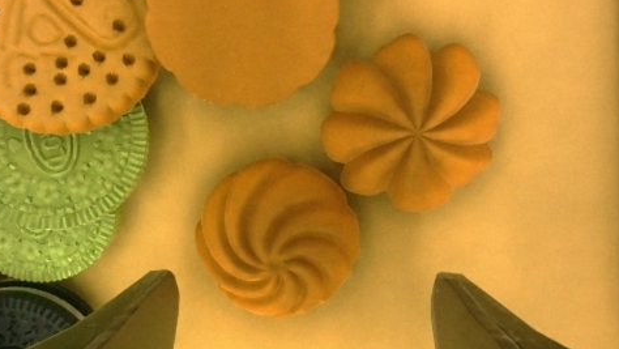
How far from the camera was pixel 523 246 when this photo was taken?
0.608ft

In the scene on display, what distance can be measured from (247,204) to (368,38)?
0.165 feet

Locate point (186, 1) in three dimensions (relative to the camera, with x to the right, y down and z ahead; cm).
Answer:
(-2.6, -3.7, 15.2)

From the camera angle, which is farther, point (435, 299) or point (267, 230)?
point (267, 230)

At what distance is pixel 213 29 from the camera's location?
0.511 ft

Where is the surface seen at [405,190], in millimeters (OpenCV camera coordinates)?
(23, 4, 170)

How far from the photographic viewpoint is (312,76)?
163 millimetres

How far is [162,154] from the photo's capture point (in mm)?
184

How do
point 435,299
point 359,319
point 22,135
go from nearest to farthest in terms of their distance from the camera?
point 435,299 < point 22,135 < point 359,319

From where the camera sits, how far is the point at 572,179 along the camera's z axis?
0.590ft

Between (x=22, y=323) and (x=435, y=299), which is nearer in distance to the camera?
(x=435, y=299)

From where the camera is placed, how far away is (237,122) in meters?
0.181

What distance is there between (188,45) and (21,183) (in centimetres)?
5.2

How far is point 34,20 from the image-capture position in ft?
0.519

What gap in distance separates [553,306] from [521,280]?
12mm

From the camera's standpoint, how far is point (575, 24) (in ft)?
0.557

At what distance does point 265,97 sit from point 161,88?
31mm
